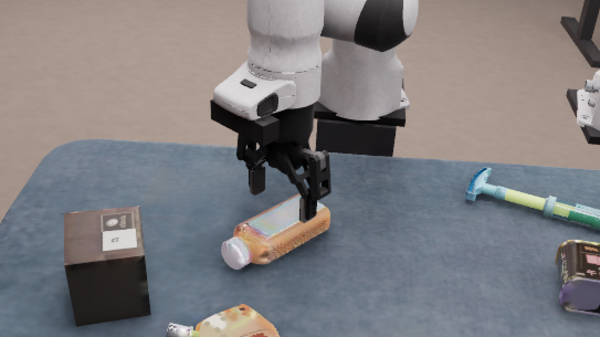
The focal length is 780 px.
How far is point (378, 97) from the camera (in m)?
1.373
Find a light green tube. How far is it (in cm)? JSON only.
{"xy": [540, 203], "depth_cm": 117.4}
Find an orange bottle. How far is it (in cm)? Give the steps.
Pixel: (269, 235)
Opposite edges: (272, 206), (294, 248)
Apparent span = sqrt((294 - 272)^2 + (248 - 206)^2) = 47 px
Actual span: about 6.6 cm
Depth = focal length * actual span / apparent span = 780 * 6.6 / 47 = 109.5 cm
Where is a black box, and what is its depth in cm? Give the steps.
Pixel: (114, 267)
Opposite edges: (99, 210), (110, 321)
Apparent span = sqrt((110 - 99)^2 + (321 - 210)^2) = 112 px
Actual span: about 13.2 cm
Depth = focal length * actual span / apparent span = 780 * 13.2 / 112 = 91.9 cm
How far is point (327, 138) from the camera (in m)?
1.401
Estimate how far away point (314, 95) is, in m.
0.930
